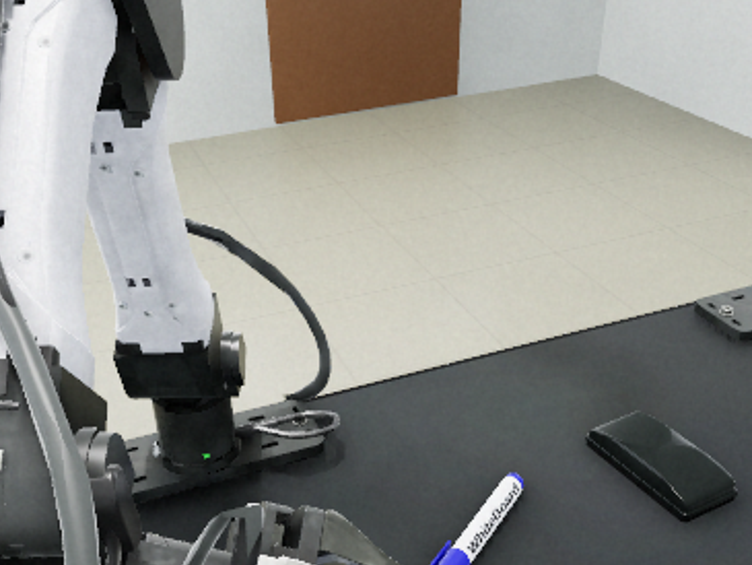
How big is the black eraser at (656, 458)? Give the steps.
Real span ≈ 10.7 cm
Edges: (610, 420), (717, 507)
Apparent span = √((717 − 610)² + (507 − 420)²) = 138 px
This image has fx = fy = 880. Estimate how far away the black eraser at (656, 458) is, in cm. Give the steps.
Distance from the camera = focal length × real span / apparent span = 880 × 10.7 / 138 = 68.2 cm
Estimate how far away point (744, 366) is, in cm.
81.6
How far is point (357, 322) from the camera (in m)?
2.355
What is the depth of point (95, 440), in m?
0.318
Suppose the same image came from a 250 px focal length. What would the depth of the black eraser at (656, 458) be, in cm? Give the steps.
Distance from the camera = focal length × real span / apparent span = 250 × 10.7 / 138 = 19.4 cm
